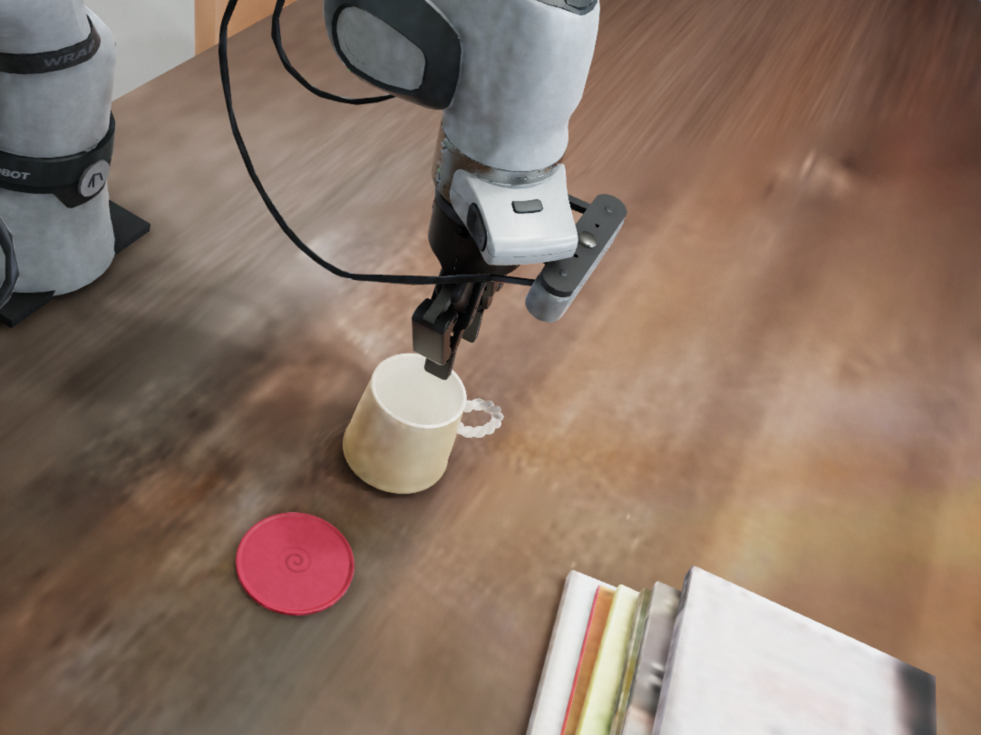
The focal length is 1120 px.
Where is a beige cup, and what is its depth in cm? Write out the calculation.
Position in the image: (393, 416)
Edges: (370, 484), (455, 373)
Size in pixels = sqrt((455 - 370)^2 + (484 - 373)^2) = 140 px
True size: about 11.4 cm
Depth = focal length * true size / size in pixels = 1120 * 11.4 / 140 = 91.2 cm
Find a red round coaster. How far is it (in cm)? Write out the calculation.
Position in the image: (312, 567)
Edges: (235, 563), (354, 563)
Size in pixels = 354 - 235 = 119 px
True size: about 8.8 cm
Depth = focal length * true size / size in pixels = 1120 * 8.8 / 119 = 82.8 cm
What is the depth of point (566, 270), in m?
0.77
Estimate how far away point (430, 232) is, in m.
0.82
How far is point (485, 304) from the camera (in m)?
0.91
